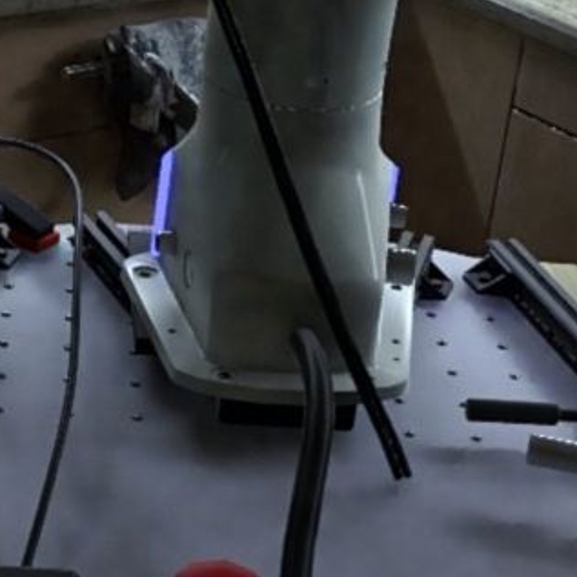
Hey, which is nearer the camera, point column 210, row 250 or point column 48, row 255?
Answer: point column 210, row 250
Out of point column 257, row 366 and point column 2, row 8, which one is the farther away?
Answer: point column 2, row 8
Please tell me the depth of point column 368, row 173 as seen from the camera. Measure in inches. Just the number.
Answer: 44.2
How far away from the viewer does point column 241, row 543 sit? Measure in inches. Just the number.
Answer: 38.8
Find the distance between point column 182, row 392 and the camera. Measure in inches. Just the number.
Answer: 44.2
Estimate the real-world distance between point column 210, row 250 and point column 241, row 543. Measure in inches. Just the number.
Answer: 7.3
